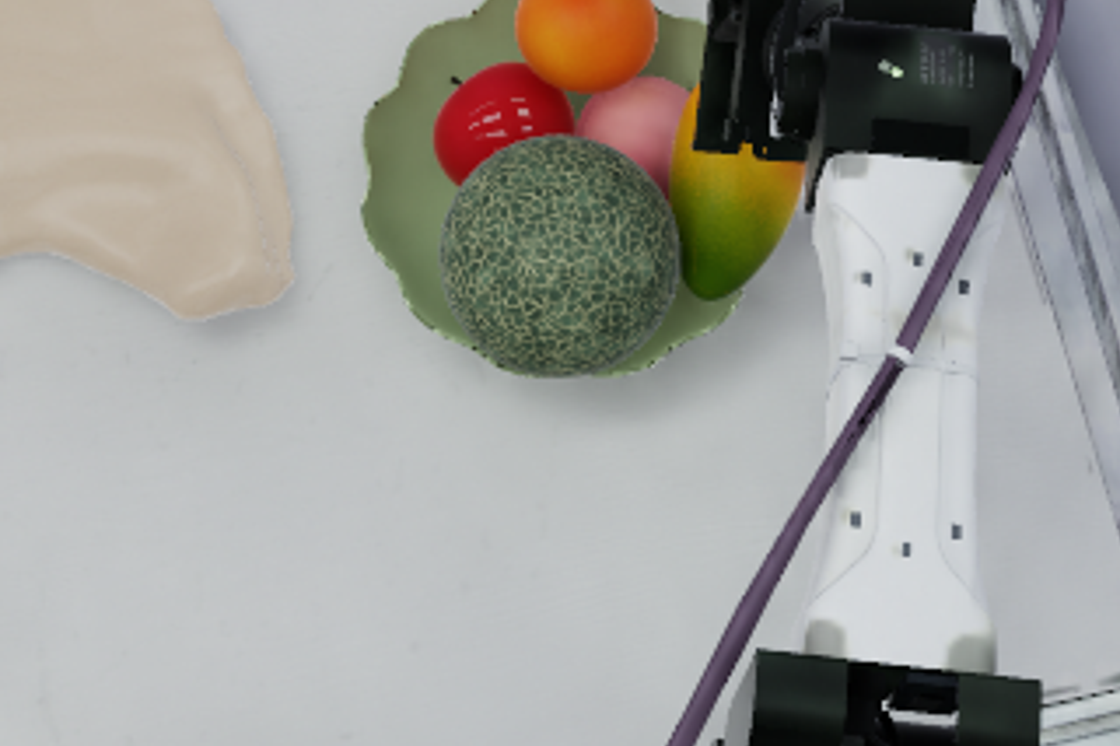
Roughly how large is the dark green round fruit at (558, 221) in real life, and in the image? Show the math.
Real size ≈ 12.3 cm
Endpoints: (558, 133), (558, 377)
Apparent size = 377 - 133 = 244 px
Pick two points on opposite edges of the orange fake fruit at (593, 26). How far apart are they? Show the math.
Real size ≈ 7.5 cm
Endpoints: (515, 26), (657, 26)
Apparent size = 657 - 515 = 142 px
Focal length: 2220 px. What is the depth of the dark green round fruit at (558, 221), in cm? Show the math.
Depth = focal length × real size / apparent size = 2220 × 12.3 / 244 = 111.9 cm
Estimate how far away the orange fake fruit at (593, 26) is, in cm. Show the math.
Depth = focal length × real size / apparent size = 2220 × 7.5 / 142 = 117.3 cm
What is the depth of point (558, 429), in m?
1.205
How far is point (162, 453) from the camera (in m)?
1.201
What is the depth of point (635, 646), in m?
1.168
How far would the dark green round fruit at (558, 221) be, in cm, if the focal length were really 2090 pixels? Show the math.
Depth = focal length × real size / apparent size = 2090 × 12.3 / 244 = 105.4 cm
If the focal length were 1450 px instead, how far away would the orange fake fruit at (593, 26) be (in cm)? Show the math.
Depth = focal length × real size / apparent size = 1450 × 7.5 / 142 = 76.6 cm
